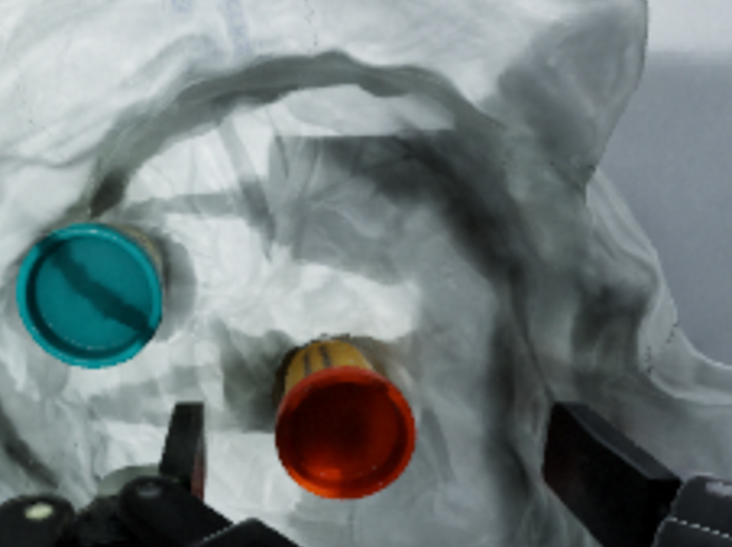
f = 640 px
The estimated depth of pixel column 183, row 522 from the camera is 3.8 in.
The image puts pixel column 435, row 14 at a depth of 6.5 in.
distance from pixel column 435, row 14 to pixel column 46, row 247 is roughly 5.3 in
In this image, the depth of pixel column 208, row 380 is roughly 10.6 in.
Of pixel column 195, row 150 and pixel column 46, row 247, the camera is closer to pixel column 46, row 247.
